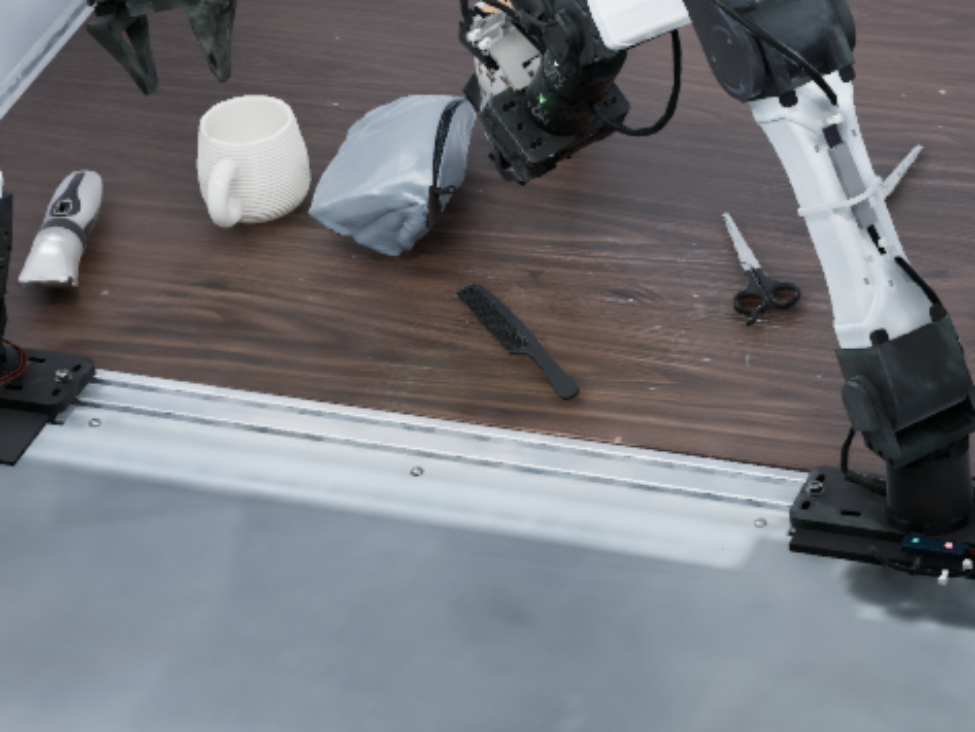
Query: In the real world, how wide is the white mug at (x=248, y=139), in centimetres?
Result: About 9 cm.
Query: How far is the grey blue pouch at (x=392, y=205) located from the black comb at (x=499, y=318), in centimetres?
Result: About 14 cm.
